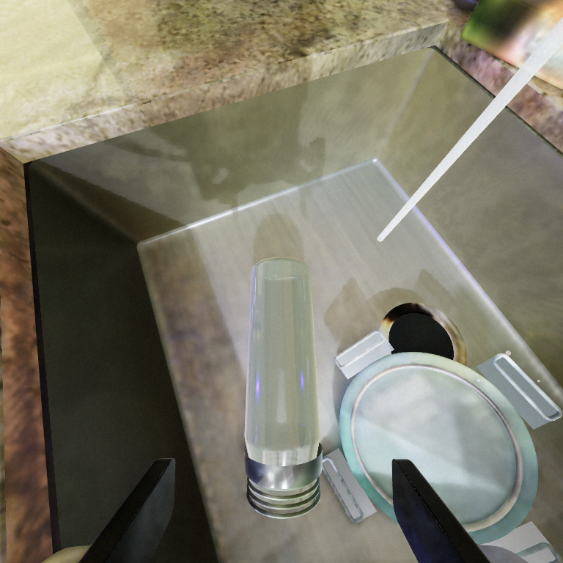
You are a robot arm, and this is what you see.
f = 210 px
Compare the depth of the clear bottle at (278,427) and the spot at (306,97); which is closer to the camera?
clear bottle at (278,427)
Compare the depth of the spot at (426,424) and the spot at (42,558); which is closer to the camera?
spot at (42,558)
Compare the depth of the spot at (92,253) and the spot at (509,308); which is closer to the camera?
spot at (92,253)
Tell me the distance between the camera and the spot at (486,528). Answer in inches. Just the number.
6.5
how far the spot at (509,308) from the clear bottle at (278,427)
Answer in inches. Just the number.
11.6
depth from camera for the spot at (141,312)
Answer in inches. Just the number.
9.0
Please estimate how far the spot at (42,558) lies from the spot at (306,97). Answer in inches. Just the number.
13.6
